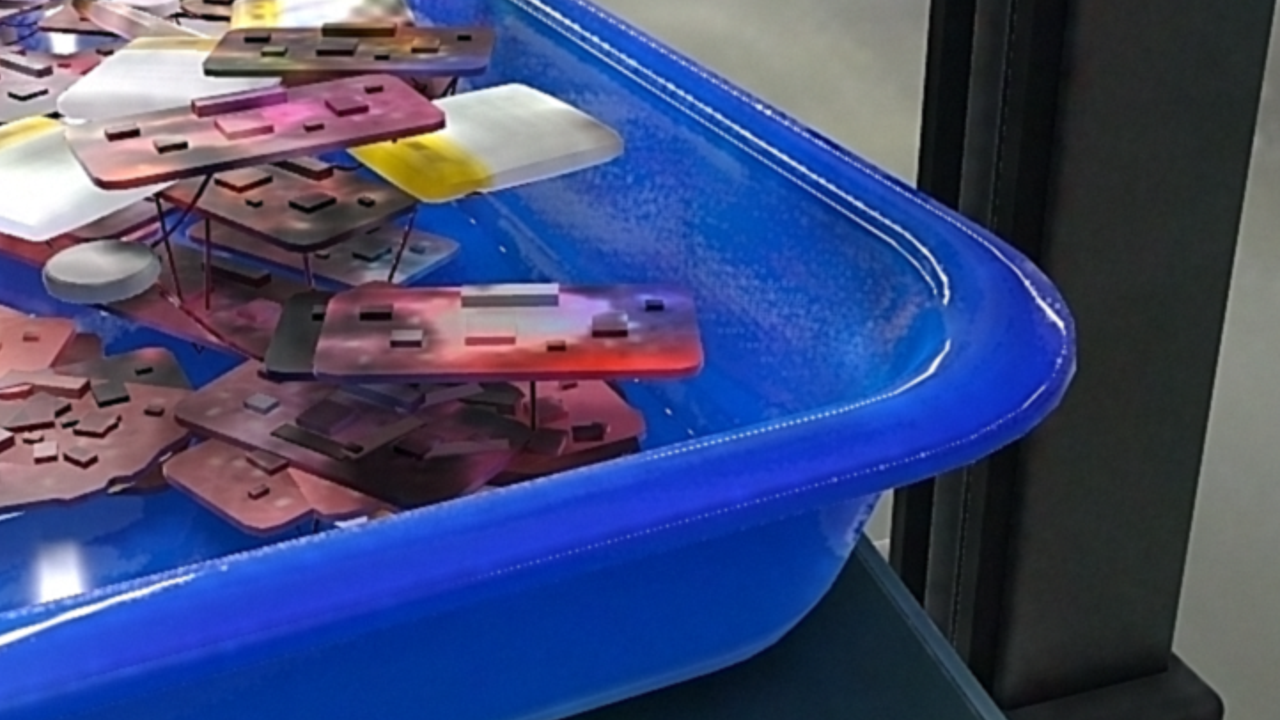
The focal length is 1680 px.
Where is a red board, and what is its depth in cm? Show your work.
Position in the image: (587, 337)
Opposite edges: (319, 336), (698, 329)
Span in pixels = sqrt((698 - 319)^2 + (336 - 329)^2) = 379 px
Real span: about 3.3 cm
Distance = focal length * real span / span in pixels = 1680 * 3.3 / 379 = 14.6 cm
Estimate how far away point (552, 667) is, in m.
0.128
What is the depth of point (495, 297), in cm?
15.2
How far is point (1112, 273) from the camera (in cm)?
73.7
